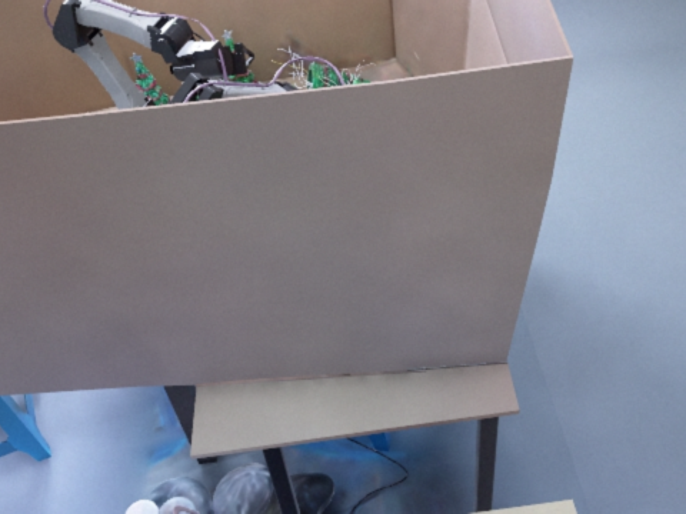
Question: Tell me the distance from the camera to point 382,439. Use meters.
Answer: 2.20 metres.

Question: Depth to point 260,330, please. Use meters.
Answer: 1.45 metres.

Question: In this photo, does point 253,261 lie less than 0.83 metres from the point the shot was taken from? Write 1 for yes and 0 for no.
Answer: 0

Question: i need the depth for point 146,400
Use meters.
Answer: 2.43 metres.

